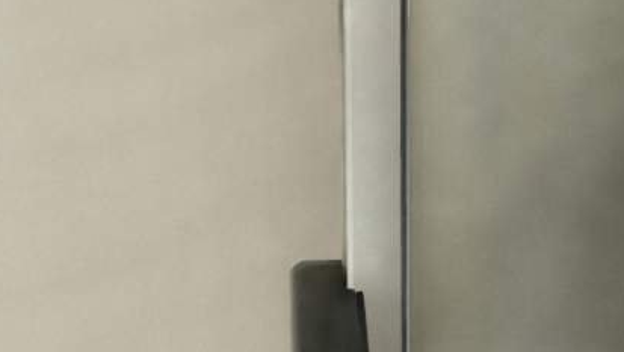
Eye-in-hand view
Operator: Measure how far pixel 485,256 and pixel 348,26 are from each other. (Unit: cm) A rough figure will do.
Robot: around 3 centimetres
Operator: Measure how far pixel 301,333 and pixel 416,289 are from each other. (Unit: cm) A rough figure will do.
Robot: around 2 centimetres
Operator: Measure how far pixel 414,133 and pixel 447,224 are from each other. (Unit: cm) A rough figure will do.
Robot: around 1 centimetre
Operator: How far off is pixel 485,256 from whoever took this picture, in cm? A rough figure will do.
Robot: around 16 centimetres
